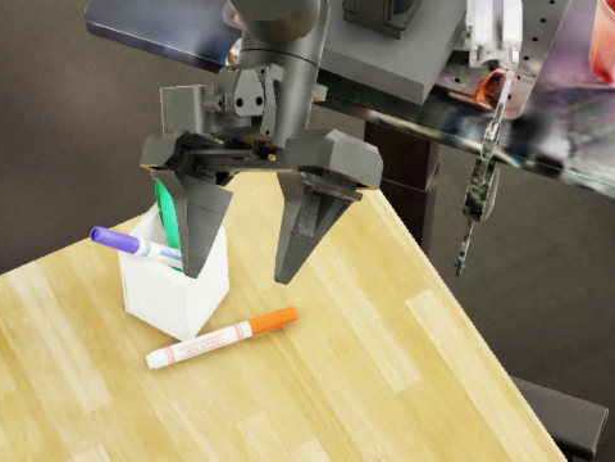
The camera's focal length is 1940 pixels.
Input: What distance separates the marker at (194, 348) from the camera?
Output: 1.66 m
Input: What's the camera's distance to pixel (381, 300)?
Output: 1.71 m
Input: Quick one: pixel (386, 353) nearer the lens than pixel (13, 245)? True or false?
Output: true
